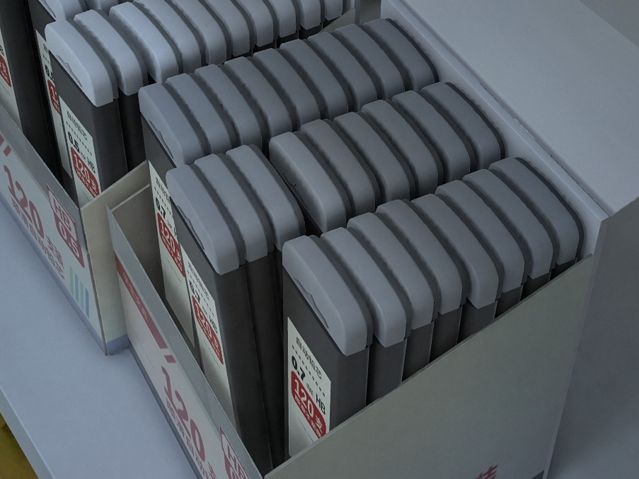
What's the range from the camera to the point at x=277, y=85?
(a) 597 mm
(b) 339 mm
(c) 1051 mm
(d) 193 mm
b
How long would a straight line from the point at x=366, y=90 to the grey topped lead case near x=315, y=295 be?
(a) 118 mm
(b) 75 mm
b
How long would a straight line from the point at x=240, y=299 to the point at x=277, y=85 be?
(a) 141 mm
(b) 65 mm
b
